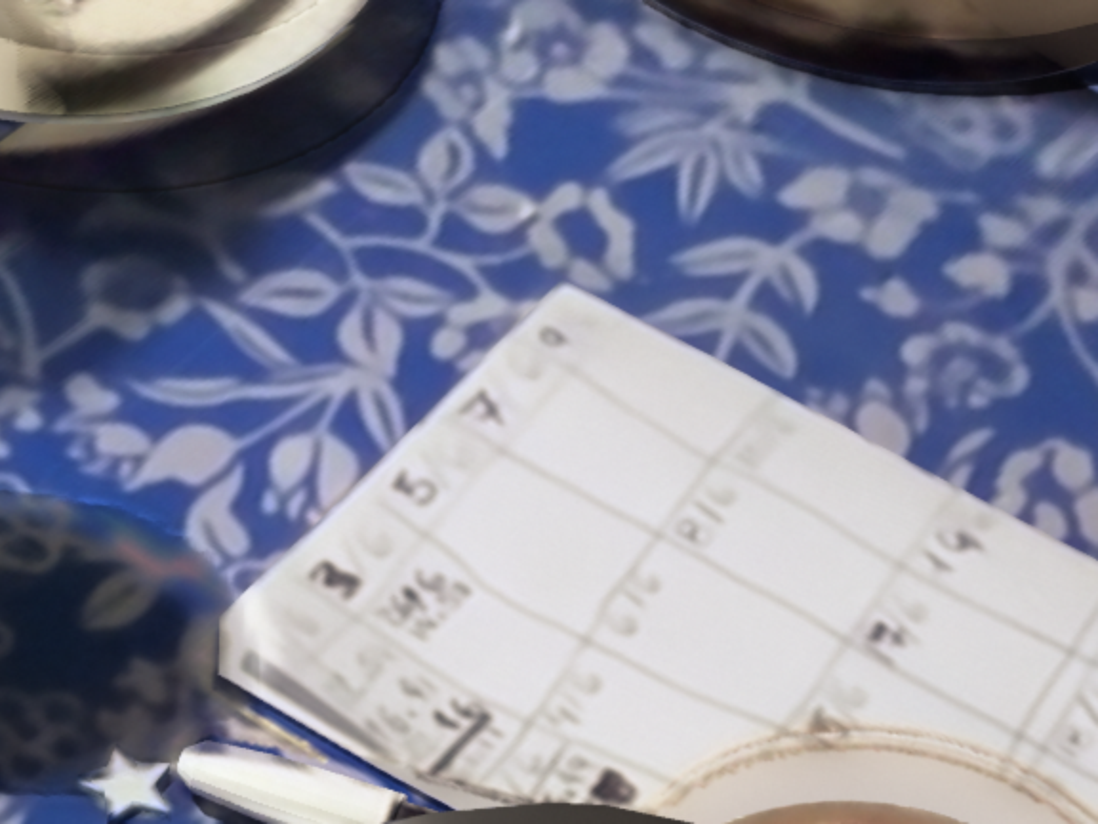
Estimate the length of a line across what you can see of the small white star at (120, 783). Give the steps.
Physical span ≈ 1.3 cm
Endpoints: (78, 779), (158, 788)
Span in pixels = √((158 − 78)² + (788 − 779)²) = 81 px
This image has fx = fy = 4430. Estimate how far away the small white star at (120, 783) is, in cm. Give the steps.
Depth = focal length × physical span / span in pixels = 4430 × 1.3 / 81 = 71.1 cm
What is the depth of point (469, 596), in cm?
72.1
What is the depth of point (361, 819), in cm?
67.6
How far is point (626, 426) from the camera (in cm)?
75.1
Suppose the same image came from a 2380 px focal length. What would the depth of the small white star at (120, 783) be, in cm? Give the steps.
Depth = focal length × physical span / span in pixels = 2380 × 1.3 / 81 = 38.2 cm
